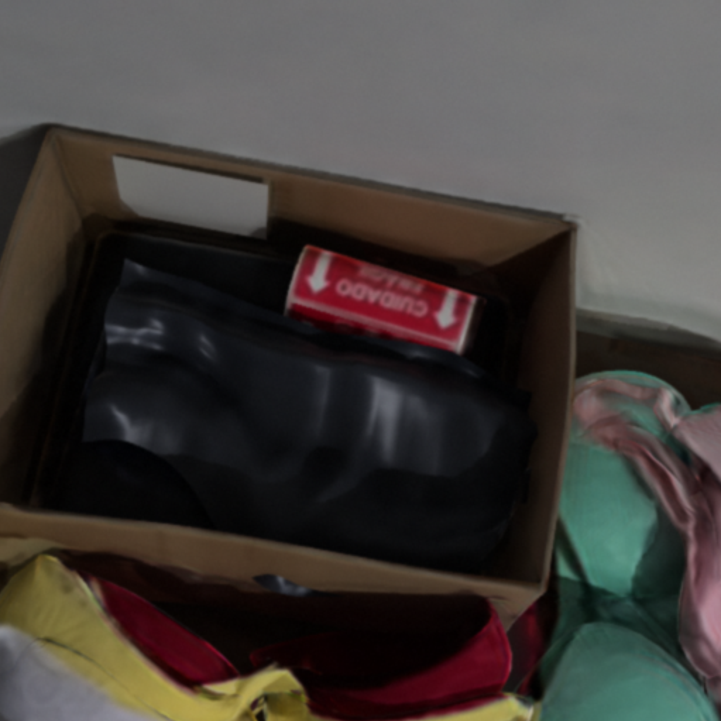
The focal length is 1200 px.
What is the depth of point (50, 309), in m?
0.708
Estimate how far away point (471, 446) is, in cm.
68.6
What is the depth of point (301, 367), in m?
0.672
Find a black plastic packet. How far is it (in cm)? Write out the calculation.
Position in the image: (449, 467)
Endpoints: (100, 374), (527, 496)
Apparent size = √((527 - 100)² + (496 - 374)²) = 444 px
Real size ≈ 24.6 cm
Distance from the camera = focal length · real size / apparent size = 1200 · 24.6 / 444 = 66.5 cm
